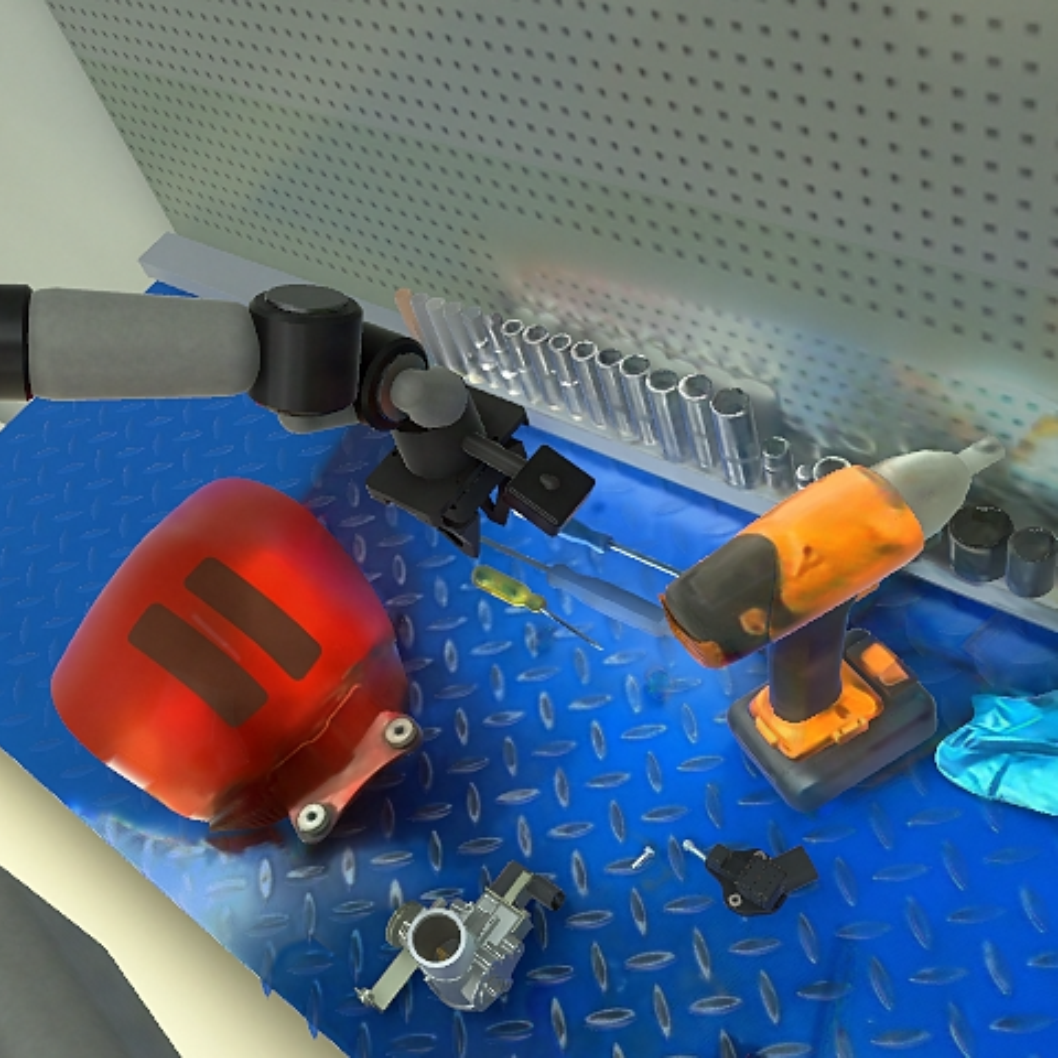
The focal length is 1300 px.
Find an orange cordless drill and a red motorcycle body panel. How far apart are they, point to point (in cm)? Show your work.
Orange cordless drill: pixel (836, 726), depth ~ 77.4 cm
Red motorcycle body panel: pixel (281, 686), depth ~ 84.5 cm
Offset across the image ~ 33.4 cm
Depth offset = 84.5 - 77.4 = 7.1 cm
Total distance = sqrt(offset across the image**2 + depth offset**2) = sqrt(33.4**2 + 7.1**2) = 34.1 cm
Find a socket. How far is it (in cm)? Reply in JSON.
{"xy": [642, 413], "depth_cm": 96.4}
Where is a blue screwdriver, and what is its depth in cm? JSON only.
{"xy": [600, 538], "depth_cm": 97.4}
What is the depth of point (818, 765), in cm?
77.6
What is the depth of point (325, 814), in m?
0.848
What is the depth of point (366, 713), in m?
0.884
